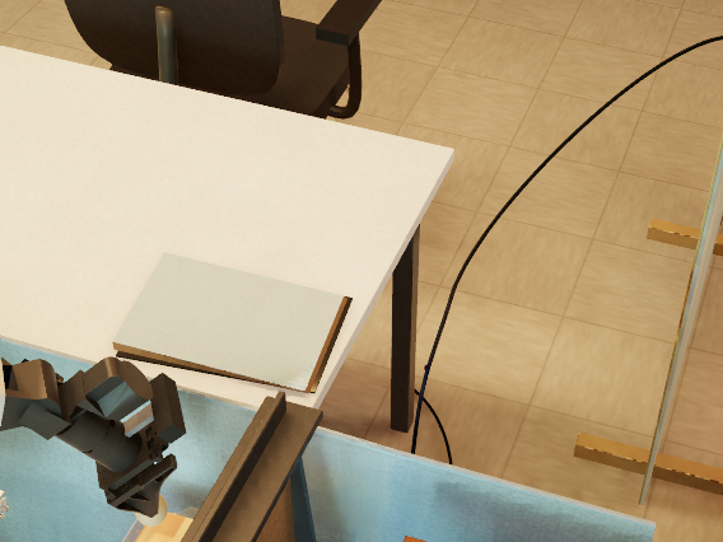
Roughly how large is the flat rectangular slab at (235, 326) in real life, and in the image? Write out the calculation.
True size ≈ 31.1 cm
Endpoints: (135, 303), (332, 350)
Size in the image = √((332 - 135)² + (350 - 303)²) = 203 px
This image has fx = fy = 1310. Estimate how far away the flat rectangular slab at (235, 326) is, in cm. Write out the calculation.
Depth = focal length · true size / size in the image = 1310 · 31.1 / 203 = 200.7 cm
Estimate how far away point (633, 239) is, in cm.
329.2
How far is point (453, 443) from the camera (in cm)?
276.8
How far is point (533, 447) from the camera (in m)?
2.775
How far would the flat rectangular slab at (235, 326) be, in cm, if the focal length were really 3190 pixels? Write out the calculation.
Depth = focal length · true size / size in the image = 3190 · 31.1 / 203 = 488.7 cm
